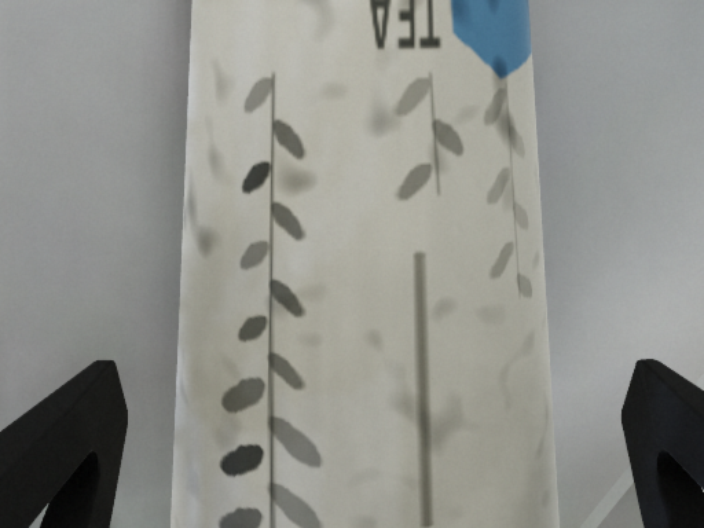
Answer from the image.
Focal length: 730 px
To line the gripper up with pixel x=613, y=297, it needs to move 7 centimeters right.
Along the camera's viewing axis, pixel x=44, y=358 is 16 centimeters out.
The gap from the gripper tips to pixel x=123, y=139 is around 7 centimeters.
Lining my fingers up with pixel x=44, y=358 takes a sideways move of 7 centimeters left.
